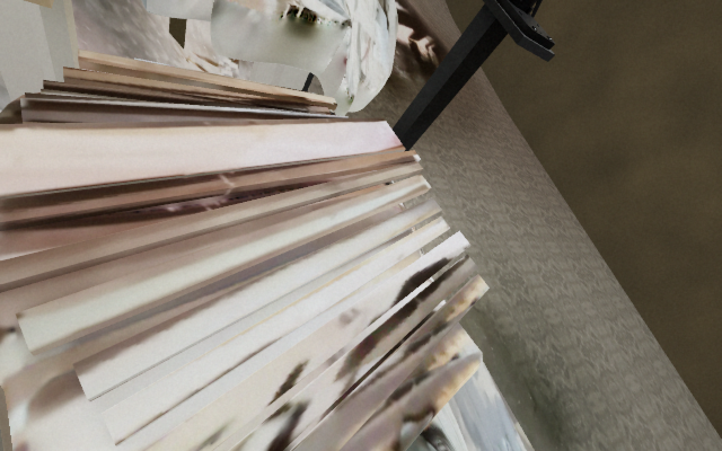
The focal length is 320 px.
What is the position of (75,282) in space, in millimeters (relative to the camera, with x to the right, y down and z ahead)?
(-148, 30, 168)

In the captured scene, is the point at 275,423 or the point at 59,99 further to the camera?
the point at 59,99

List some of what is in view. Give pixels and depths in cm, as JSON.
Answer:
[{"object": "strip", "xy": [126, 300], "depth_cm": 17.0}]

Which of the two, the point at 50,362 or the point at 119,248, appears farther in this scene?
the point at 119,248

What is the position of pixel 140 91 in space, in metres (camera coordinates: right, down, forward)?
(-0.242, -0.147, 0.355)

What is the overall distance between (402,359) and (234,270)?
140 mm

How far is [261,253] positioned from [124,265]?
0.076 metres

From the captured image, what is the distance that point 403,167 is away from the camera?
347 millimetres

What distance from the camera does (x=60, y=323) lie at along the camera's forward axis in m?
0.153

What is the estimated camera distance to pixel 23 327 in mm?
146

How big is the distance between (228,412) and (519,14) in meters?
0.568

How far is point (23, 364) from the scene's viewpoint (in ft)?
0.475

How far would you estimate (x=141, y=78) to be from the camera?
36.6 cm

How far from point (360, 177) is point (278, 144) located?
3.12 inches

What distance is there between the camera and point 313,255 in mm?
241

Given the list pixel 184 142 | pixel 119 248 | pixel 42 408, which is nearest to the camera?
pixel 42 408

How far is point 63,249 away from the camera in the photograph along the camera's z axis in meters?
0.163

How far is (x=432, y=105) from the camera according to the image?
0.623 metres
